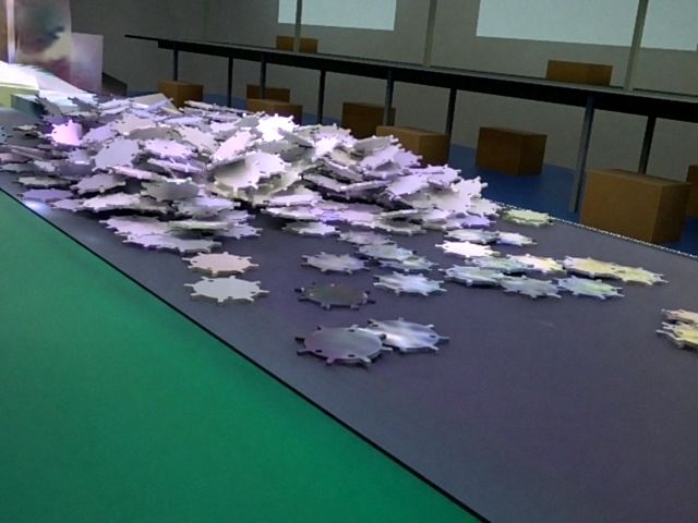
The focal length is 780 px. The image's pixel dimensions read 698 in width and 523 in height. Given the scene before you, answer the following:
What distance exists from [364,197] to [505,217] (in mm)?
123

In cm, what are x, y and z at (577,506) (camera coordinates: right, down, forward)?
(7.1, 7.6, 24.2)

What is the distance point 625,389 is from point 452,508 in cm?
13.0

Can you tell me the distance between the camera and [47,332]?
343 mm

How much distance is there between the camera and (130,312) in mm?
377

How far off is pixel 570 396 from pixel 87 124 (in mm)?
534

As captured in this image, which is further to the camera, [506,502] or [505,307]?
[505,307]

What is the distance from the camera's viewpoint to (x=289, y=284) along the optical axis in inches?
17.07

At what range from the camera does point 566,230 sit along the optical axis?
63.9 cm

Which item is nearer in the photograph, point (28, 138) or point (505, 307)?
point (505, 307)

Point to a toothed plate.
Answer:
[477, 278]

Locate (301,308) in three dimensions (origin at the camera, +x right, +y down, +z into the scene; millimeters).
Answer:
(-24, 24, 397)

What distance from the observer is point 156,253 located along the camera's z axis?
18.50 inches

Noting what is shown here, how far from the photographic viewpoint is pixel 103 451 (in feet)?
0.829

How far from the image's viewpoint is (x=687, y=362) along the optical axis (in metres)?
0.372

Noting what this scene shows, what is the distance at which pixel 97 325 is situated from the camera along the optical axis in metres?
0.357

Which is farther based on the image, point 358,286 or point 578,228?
point 578,228
